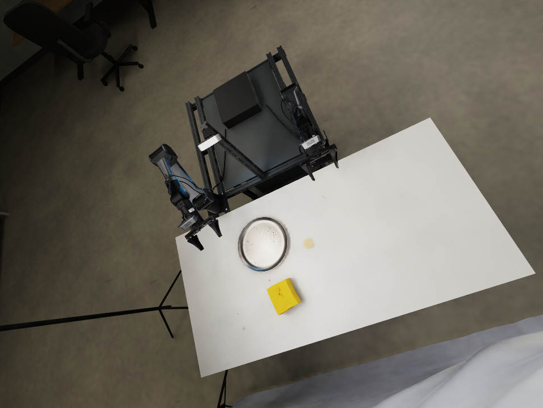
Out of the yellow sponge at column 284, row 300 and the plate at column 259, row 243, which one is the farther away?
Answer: The plate
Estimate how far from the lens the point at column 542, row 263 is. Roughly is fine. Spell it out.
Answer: One hundred forty-seven centimetres
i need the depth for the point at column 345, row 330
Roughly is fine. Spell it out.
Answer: One hundred nine centimetres
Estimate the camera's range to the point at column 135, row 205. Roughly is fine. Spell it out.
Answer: Two hundred seventy-eight centimetres
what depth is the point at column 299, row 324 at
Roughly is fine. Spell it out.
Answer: One hundred seventeen centimetres
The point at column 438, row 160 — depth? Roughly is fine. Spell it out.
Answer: One hundred twelve centimetres
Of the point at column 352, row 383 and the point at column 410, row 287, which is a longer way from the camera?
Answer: The point at column 352, row 383
